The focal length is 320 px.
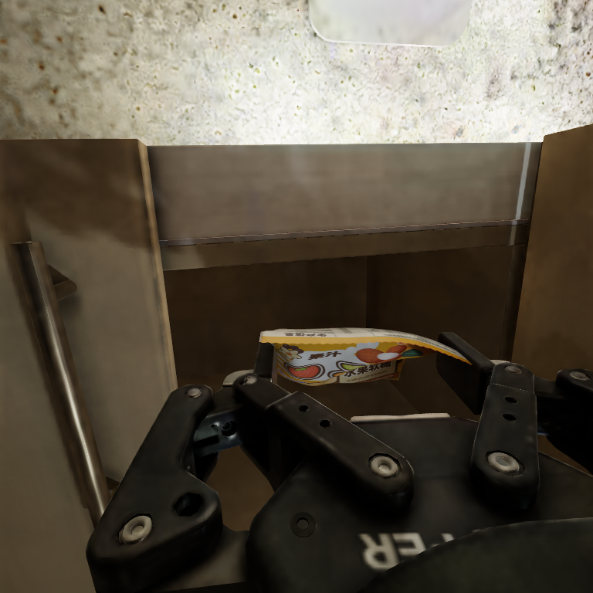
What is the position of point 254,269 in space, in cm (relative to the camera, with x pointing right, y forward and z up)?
(-6.8, 51.2, 4.3)

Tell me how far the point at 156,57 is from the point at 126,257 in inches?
14.59

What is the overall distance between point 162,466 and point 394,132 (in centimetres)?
53.8

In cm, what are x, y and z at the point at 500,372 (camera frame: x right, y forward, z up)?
(7.2, 11.1, -2.7)

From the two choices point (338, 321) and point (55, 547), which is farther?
point (338, 321)

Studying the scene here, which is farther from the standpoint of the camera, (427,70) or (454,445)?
(427,70)

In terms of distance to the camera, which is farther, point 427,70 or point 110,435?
point 427,70

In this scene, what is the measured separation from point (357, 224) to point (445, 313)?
0.18 metres

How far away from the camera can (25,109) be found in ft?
1.29

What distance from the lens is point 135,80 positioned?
40.8 cm

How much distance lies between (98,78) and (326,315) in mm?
462

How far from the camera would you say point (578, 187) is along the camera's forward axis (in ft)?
0.63

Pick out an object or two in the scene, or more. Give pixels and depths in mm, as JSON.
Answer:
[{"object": "candy packet", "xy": [318, 349], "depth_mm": 141}]

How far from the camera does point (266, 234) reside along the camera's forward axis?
8.50 inches

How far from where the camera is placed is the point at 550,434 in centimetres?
10.8

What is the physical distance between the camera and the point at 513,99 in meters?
0.51

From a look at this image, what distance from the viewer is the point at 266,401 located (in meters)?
0.10

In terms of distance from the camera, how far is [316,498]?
6.7cm
